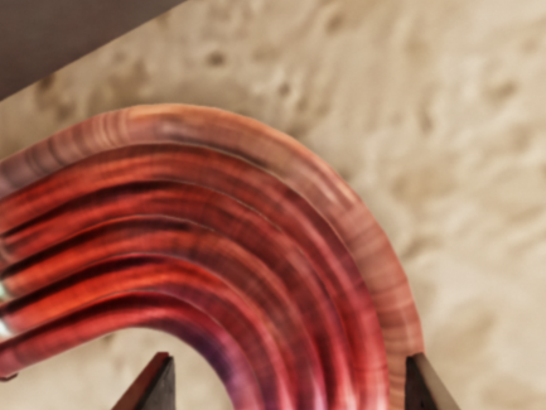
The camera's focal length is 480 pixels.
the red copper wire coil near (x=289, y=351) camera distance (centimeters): 17.3
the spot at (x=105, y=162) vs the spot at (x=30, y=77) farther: spot at (x=105, y=162)
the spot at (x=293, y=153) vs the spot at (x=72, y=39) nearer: spot at (x=72, y=39)
